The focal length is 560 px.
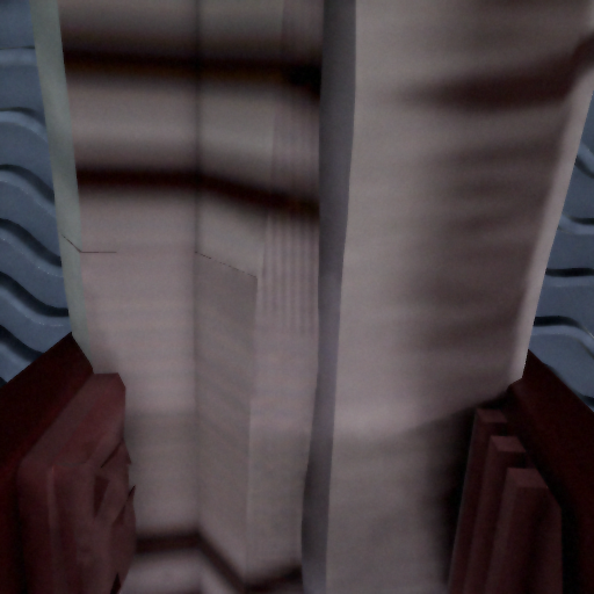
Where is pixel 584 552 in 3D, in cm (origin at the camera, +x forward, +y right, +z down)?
(3.4, 1.7, 1.5)

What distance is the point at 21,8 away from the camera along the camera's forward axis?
0.108 metres

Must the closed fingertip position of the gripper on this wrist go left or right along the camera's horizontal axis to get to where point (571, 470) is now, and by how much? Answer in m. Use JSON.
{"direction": "right", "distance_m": 0.017}

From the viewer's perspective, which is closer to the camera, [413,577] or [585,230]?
[413,577]

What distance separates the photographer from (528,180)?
1.56 inches

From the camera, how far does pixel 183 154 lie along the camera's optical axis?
43 millimetres

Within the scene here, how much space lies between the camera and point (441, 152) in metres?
0.038

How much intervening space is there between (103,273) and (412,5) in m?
0.030

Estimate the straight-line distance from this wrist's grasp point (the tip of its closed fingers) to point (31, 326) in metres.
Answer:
0.080

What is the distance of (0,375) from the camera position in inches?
5.28

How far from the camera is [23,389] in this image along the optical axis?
0.044 metres

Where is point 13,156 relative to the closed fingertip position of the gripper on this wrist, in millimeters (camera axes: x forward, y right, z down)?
(38, -60, -37)

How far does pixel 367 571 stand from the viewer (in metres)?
0.051

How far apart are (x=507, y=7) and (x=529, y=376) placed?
0.030m

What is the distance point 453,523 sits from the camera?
0.050 m

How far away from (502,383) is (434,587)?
0.071ft

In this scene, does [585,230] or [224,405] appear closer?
[224,405]

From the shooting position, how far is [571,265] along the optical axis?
122mm

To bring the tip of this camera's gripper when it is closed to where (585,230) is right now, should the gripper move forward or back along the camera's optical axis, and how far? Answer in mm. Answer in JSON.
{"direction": "forward", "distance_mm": 36}

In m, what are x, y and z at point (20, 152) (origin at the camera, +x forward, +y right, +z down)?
(0.117, -0.058, -0.030)

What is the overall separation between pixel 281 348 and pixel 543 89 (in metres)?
0.026

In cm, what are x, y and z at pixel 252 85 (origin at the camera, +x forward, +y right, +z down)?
(3.7, -0.3, -1.4)

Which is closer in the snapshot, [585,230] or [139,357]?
[139,357]
